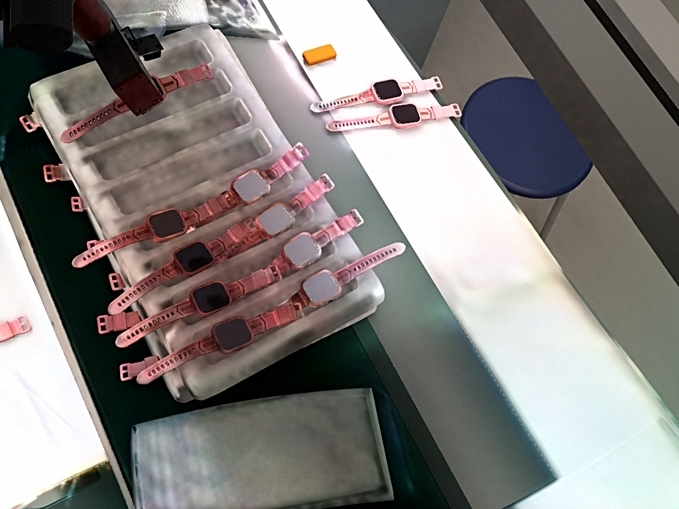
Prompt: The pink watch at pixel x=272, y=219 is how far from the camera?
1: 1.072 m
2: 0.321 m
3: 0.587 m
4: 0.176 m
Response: 1

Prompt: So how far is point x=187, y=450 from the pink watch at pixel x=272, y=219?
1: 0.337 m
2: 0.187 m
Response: 1

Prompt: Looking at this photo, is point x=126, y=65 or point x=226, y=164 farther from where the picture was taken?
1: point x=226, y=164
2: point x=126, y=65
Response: 1

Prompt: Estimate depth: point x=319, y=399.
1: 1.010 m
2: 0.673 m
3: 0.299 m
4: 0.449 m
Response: 1

